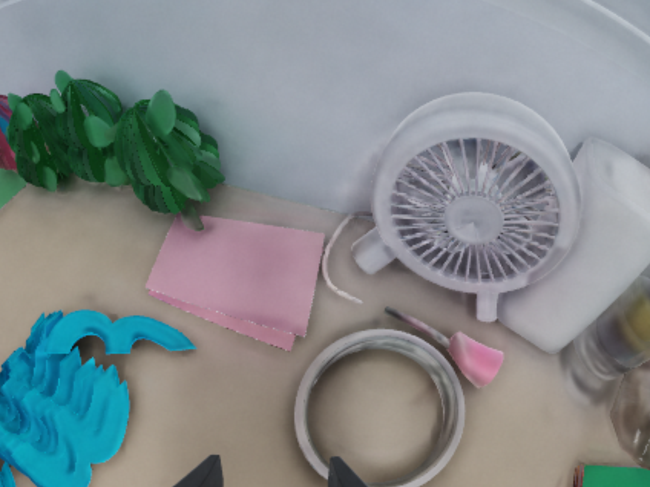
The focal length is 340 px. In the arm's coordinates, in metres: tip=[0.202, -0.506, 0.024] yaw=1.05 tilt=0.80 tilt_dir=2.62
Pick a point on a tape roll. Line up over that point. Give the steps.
Tape roll: at (449, 421)
Going straight down, the gripper lands at: (279, 469)
Error right in the image: about 0.093 m
Error up in the image: about 0.017 m
Image right, in the arm's axes = (cos(yaw), sin(yaw)) = (cos(1.05), sin(1.05)) = (0.498, 0.867)
Image up, in the arm's axes = (-sin(yaw), cos(yaw)) = (-0.867, 0.498)
Move = error right * image right + error up * image up = 0.093 * (0.498, 0.867) + 0.017 * (-0.867, 0.498) = (0.032, 0.089) m
New position = tip + move = (0.202, -0.506) + (0.032, 0.089) = (0.234, -0.417) m
Distance to move = sqrt(0.032^2 + 0.089^2) = 0.095 m
Lined up to begin with (within 0.02 m)? 0.095 >= 0.02, so no
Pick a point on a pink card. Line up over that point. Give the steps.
Pink card: at (262, 258)
Going straight down, the gripper lands at: (279, 469)
Error right in the image: about -0.012 m
Error up in the image: about 0.136 m
Image right, in the arm's axes = (cos(yaw), sin(yaw)) = (cos(1.05), sin(1.05)) = (0.498, 0.867)
Image up, in the arm's axes = (-sin(yaw), cos(yaw)) = (-0.867, 0.498)
Move = error right * image right + error up * image up = -0.012 * (0.498, 0.867) + 0.136 * (-0.867, 0.498) = (-0.124, 0.057) m
New position = tip + move = (0.202, -0.506) + (-0.124, 0.057) = (0.078, -0.449) m
Distance to move = sqrt((-0.124)^2 + 0.057^2) = 0.136 m
Lined up to begin with (within 0.02 m)? 0.136 >= 0.02, so no
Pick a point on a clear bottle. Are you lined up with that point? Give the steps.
Clear bottle: at (647, 303)
Going straight down, the gripper lands at: (279, 469)
Error right in the image: about 0.216 m
Error up in the image: about 0.042 m
Image right, in the arm's axes = (cos(yaw), sin(yaw)) = (cos(1.05), sin(1.05)) = (0.498, 0.867)
Image up, in the arm's axes = (-sin(yaw), cos(yaw)) = (-0.867, 0.498)
Move = error right * image right + error up * image up = 0.216 * (0.498, 0.867) + 0.042 * (-0.867, 0.498) = (0.071, 0.208) m
New position = tip + move = (0.202, -0.506) + (0.071, 0.208) = (0.273, -0.298) m
Distance to move = sqrt(0.071^2 + 0.208^2) = 0.220 m
Lined up (within 0.02 m)? 0.220 >= 0.02, so no
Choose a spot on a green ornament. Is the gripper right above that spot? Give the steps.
Green ornament: at (172, 144)
Going straight down, the gripper lands at: (279, 469)
Error right in the image: about -0.072 m
Error up in the image: about 0.181 m
Image right, in the arm's axes = (cos(yaw), sin(yaw)) = (cos(1.05), sin(1.05)) = (0.498, 0.867)
Image up, in the arm's axes = (-sin(yaw), cos(yaw)) = (-0.867, 0.498)
Move = error right * image right + error up * image up = -0.072 * (0.498, 0.867) + 0.181 * (-0.867, 0.498) = (-0.193, 0.028) m
New position = tip + move = (0.202, -0.506) + (-0.193, 0.028) = (0.009, -0.478) m
Distance to move = sqrt((-0.193)^2 + 0.028^2) = 0.195 m
Lined up (within 0.02 m)? 0.195 >= 0.02, so no
